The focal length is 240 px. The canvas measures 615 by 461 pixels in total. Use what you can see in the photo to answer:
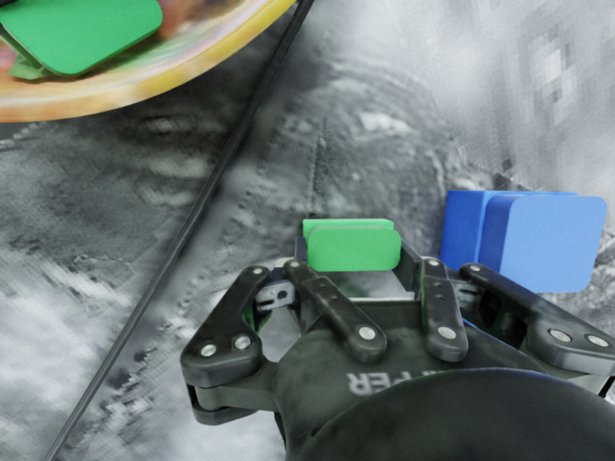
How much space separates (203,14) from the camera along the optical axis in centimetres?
12.9

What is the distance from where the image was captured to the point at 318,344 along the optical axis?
0.256 ft

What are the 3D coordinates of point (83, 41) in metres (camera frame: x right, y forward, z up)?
(-0.098, 0.103, 0.082)

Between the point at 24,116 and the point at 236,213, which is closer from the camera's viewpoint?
the point at 24,116

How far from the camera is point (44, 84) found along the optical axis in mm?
103

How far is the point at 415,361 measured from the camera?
0.237 ft

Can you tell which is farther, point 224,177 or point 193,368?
point 224,177

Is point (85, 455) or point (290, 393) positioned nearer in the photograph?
point (290, 393)

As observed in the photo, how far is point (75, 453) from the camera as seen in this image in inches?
8.50

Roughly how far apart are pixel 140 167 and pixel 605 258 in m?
0.388

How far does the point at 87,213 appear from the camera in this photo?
0.586 feet

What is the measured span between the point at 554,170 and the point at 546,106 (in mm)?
50

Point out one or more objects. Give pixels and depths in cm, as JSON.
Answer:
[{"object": "black cord", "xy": [136, 319], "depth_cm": 18.1}, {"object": "green block", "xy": [361, 241], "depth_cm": 14.7}]

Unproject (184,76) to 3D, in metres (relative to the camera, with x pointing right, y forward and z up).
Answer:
(-0.044, 0.085, 0.055)

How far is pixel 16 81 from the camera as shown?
0.338 ft

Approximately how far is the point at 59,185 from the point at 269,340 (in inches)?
7.81

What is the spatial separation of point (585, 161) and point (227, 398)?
29.2cm

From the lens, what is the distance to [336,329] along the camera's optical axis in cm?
8.0
